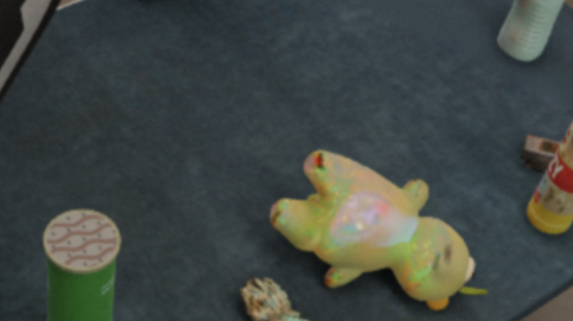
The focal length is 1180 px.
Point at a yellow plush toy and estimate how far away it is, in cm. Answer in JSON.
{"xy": [375, 215], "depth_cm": 128.8}
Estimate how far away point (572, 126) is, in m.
1.33
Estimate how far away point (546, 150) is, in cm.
149.7
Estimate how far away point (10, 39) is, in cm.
98.9
